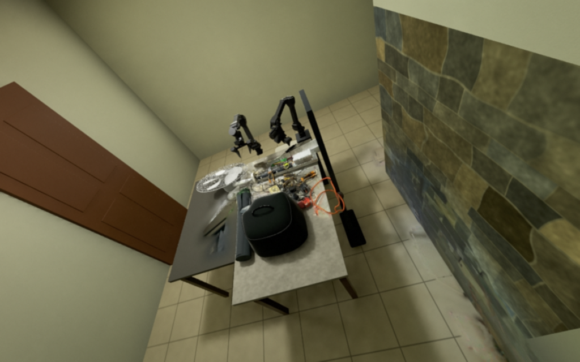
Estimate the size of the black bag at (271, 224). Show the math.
Physical span ≈ 38.9 cm
Endpoints: (244, 234), (304, 214)
Apparent span = sqrt((304 - 244)^2 + (234 - 214)^2) = 63 px
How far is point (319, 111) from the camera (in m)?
3.52
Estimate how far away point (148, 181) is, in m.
2.64
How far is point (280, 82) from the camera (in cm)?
314.2
